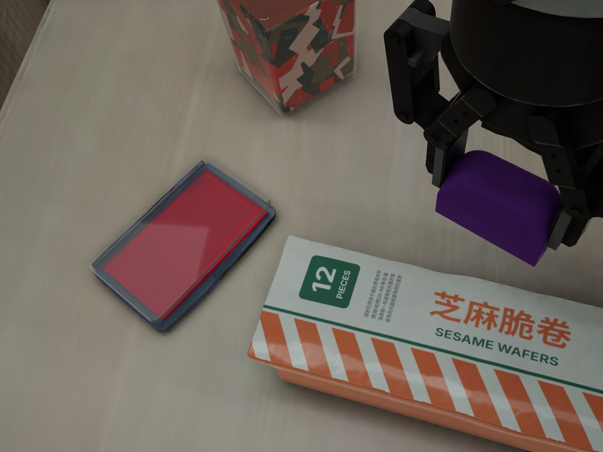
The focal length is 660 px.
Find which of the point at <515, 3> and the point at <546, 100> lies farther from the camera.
point at <546, 100>
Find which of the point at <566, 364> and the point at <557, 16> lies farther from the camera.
point at <566, 364>
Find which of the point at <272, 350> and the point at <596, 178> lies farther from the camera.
point at <272, 350>
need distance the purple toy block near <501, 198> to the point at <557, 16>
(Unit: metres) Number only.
0.143
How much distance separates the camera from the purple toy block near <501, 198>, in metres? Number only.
0.331
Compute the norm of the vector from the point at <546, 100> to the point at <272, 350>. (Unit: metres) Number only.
0.228
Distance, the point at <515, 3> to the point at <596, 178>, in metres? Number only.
0.135
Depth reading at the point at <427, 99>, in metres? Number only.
0.329
